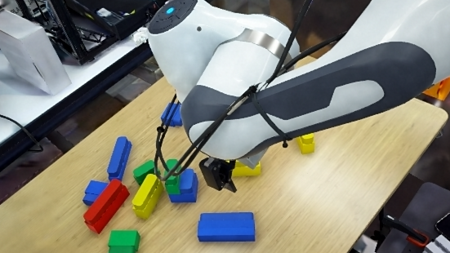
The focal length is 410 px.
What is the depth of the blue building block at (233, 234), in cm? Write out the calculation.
Real span ≈ 12.6 cm
Opposite edges: (197, 234), (254, 234)
Apparent span = 254 − 197 = 57 px
Depth = focal length × real span ÷ apparent span = 410 × 12.6 ÷ 57 = 90.6 cm
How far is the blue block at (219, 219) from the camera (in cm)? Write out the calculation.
Real span ≈ 12.5 cm
Opposite edges: (198, 220), (253, 219)
Apparent span = √((253 − 198)² + (220 − 219)²) = 55 px
Depth = focal length × real span ÷ apparent span = 410 × 12.5 ÷ 55 = 93.2 cm
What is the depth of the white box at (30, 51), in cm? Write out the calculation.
Real span ≈ 29.0 cm
Opposite edges: (2, 9), (57, 93)
Apparent span = √((57 − 2)² + (93 − 9)²) = 100 px
Depth = focal length × real span ÷ apparent span = 410 × 29.0 ÷ 100 = 118.9 cm
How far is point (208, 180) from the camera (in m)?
0.669
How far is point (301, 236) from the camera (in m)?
0.913
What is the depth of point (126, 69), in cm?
140.3
